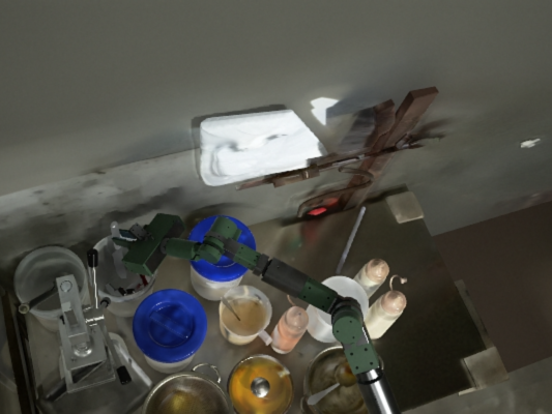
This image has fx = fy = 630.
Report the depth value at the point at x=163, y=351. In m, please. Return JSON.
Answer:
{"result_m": 1.48}
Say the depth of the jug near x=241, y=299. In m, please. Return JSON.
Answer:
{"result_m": 1.74}
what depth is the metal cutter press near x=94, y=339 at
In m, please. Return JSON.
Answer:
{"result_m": 1.36}
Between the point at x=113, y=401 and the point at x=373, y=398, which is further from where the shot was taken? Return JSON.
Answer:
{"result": "point at x=113, y=401"}
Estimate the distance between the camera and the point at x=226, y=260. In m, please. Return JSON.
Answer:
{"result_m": 1.62}
